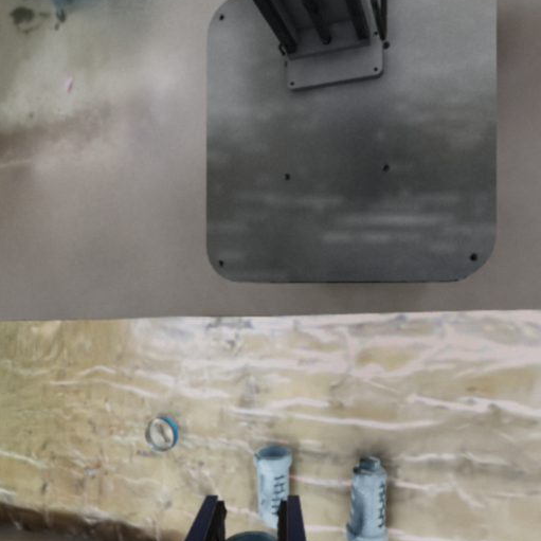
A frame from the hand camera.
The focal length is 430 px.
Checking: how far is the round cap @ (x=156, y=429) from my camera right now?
Close to 22.6 cm.
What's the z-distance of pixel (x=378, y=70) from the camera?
Pixel (x=378, y=70) sits about 73.0 cm away.
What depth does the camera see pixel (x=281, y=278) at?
It's roughly 79.3 cm from the lens.
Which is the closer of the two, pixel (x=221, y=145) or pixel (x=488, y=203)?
Pixel (x=488, y=203), by the look of it.
